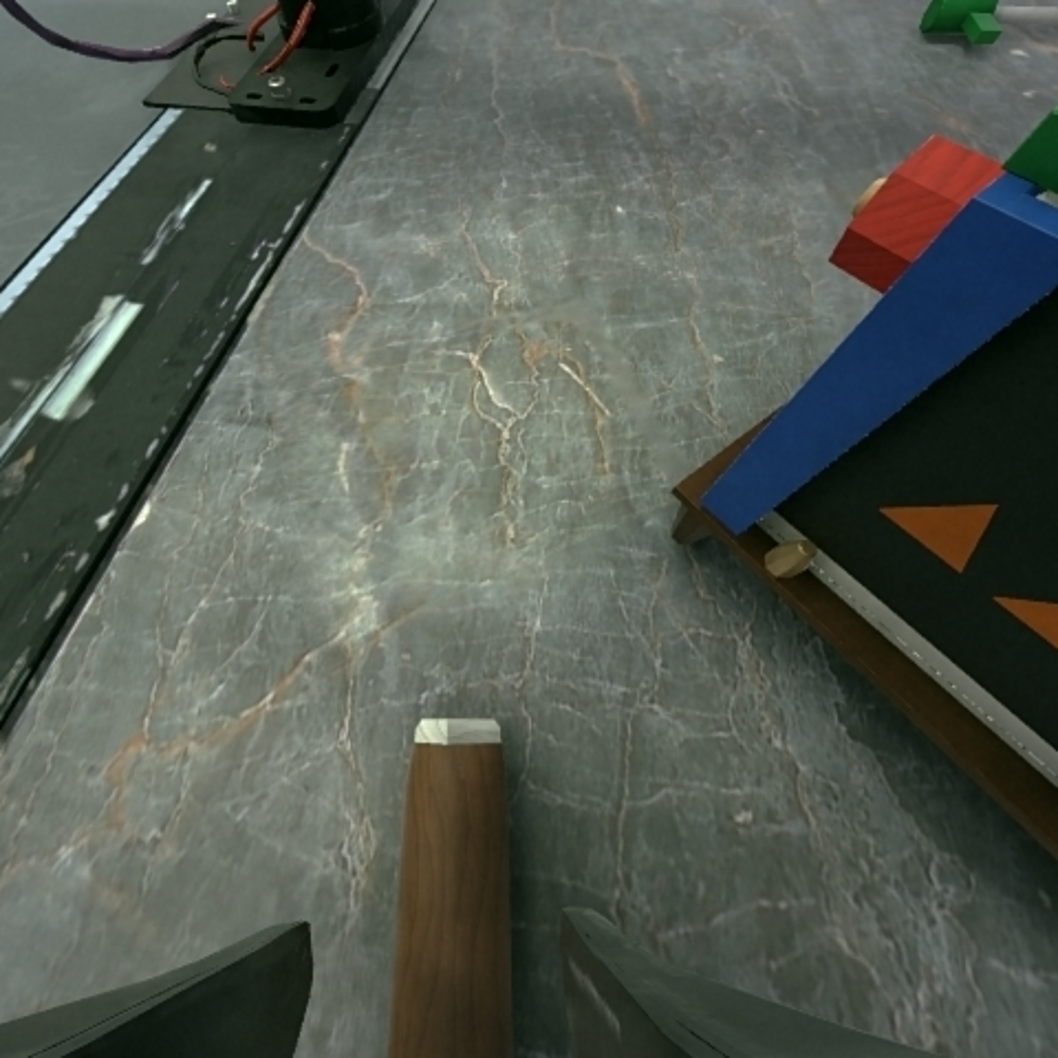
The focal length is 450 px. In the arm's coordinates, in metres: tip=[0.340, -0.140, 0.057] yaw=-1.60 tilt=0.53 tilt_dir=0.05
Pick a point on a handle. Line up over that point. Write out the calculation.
Handle: pixel (435, 922)
Spot straight below the gripper: (452, 859)
Error right in the picture ≈ -0.004 m
Error up in the picture ≈ -0.012 m
Picture right, in the arm's axes = (cos(yaw), sin(yaw)) = (cos(-1.60), sin(-1.60)) = (-0.029, -1.000)
Picture up, in the arm's axes = (-sin(yaw), cos(yaw)) = (1.000, -0.029)
Move = error right * picture right + error up * picture up = -0.004 * (-0.029, -1.000) + (-0.012) * (1.000, -0.029) = (-0.012, 0.004) m
Target = tip + move = (0.340, -0.140) + (-0.012, 0.004) = (0.328, -0.136) m
Distance to move = sqrt((-0.012)^2 + 0.004^2) = 0.013 m
Lined up to begin with (within 0.02 m)? 0.013 < 0.02, so yes
